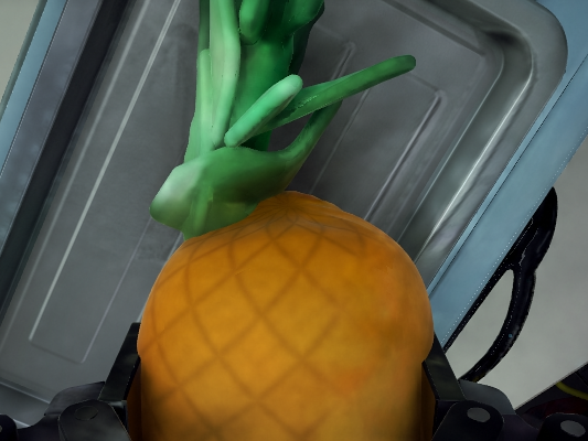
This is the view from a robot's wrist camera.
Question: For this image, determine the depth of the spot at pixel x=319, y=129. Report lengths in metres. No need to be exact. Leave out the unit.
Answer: 0.17

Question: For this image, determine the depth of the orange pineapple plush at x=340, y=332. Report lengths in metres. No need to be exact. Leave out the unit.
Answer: 0.14

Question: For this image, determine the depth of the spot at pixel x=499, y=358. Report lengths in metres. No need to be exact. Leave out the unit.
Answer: 0.27

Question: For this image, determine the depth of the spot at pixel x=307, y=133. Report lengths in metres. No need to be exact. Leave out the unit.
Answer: 0.17

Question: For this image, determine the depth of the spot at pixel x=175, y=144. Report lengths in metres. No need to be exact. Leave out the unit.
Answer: 0.22

